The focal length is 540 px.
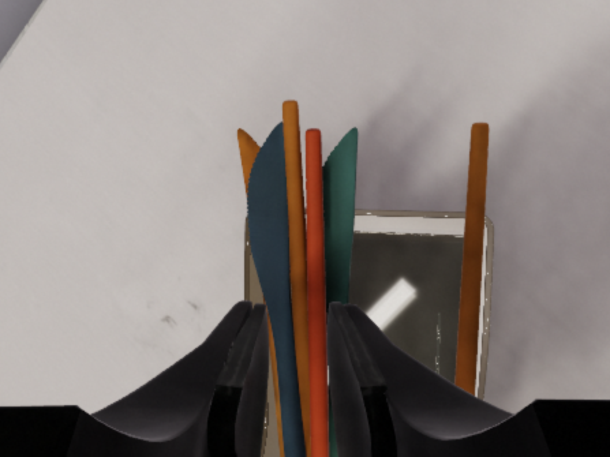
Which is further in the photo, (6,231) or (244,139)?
(6,231)

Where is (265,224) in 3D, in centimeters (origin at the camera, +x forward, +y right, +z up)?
(17.5, -1.3, 0.1)

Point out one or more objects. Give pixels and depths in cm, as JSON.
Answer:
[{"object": "dark knife", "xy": [273, 283], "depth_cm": 18.2}, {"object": "chopstick", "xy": [479, 143], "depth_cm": 15.0}]

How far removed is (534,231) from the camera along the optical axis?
0.220m

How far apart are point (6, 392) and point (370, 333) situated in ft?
0.840

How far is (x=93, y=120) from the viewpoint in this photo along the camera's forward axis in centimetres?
27.9

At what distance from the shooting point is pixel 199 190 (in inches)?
10.27

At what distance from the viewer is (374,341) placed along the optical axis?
0.370ft

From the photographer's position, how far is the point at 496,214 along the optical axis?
22.4cm

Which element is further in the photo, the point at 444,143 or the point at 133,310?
the point at 133,310

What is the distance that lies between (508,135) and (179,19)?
0.165 m

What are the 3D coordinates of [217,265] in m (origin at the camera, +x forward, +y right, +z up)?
(0.257, -0.042, -0.018)

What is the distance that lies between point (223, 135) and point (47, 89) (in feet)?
0.353

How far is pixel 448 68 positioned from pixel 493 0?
3.2cm

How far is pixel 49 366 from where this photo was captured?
0.923ft

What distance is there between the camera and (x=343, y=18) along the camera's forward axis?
24.5 centimetres

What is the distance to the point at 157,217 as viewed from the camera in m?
0.267

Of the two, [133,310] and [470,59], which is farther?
[133,310]
